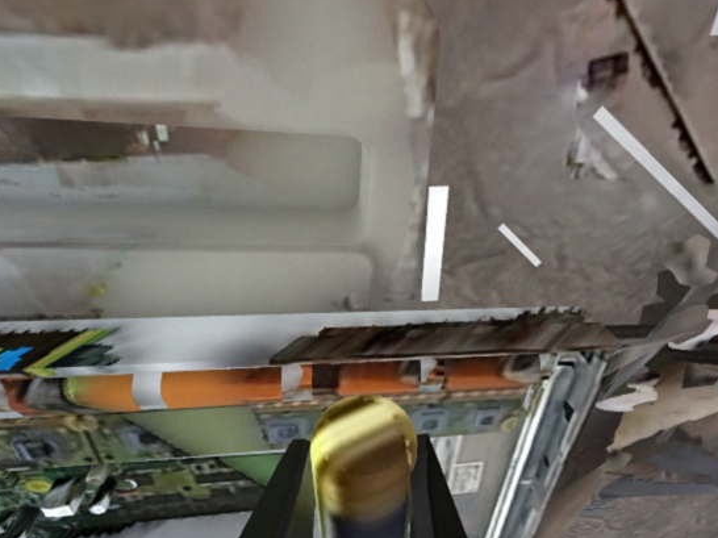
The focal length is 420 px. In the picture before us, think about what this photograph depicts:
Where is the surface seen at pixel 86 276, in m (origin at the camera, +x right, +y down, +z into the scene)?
(-0.142, 0.004, 0.232)

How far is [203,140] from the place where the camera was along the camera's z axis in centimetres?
25.8

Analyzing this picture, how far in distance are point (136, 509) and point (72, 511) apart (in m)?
0.041

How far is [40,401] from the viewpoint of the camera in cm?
22.0

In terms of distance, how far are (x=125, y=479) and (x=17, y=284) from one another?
0.436 feet

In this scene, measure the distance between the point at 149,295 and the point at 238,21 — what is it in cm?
14.8

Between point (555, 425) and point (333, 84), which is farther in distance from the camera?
point (555, 425)

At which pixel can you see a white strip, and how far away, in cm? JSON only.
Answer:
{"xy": [650, 167], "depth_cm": 51.7}

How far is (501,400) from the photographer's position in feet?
0.831

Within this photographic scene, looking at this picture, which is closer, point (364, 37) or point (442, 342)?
point (364, 37)

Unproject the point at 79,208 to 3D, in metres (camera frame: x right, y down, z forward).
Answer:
(-0.167, -0.037, 0.268)

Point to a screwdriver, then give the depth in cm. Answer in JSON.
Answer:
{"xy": [362, 458], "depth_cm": 8.1}

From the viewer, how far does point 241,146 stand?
261 millimetres

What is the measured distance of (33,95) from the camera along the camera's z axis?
0.196 meters

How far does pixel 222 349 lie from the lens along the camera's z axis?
0.224 m

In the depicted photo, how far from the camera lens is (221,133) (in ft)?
0.840

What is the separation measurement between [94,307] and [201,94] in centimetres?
13.3

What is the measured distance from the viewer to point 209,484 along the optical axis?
0.925ft

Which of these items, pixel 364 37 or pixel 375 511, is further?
pixel 364 37
